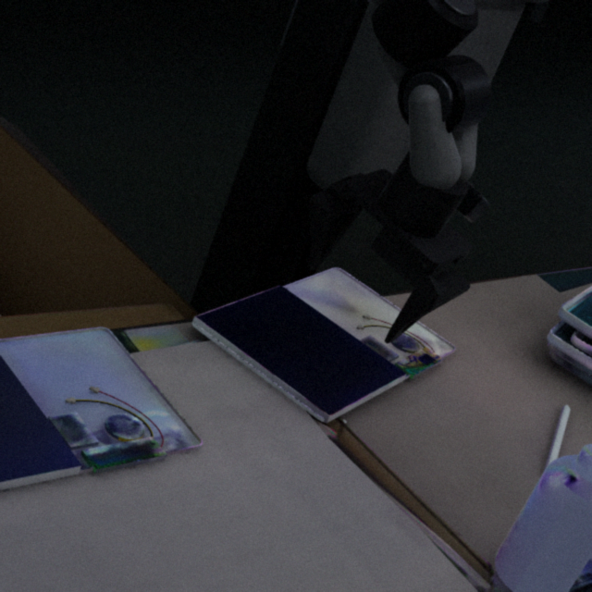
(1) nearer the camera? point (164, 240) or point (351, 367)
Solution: point (351, 367)
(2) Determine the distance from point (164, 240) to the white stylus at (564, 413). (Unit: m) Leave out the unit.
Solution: 1.706
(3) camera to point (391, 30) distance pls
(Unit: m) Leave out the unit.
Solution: 0.952
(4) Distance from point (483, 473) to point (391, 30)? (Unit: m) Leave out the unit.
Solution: 0.375
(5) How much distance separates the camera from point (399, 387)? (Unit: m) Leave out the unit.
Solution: 1.135
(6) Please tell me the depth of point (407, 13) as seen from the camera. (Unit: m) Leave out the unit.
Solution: 0.941
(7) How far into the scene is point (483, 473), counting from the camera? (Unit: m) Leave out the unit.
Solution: 1.064
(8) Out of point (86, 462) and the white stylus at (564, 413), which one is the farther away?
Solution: white stylus at (564, 413)
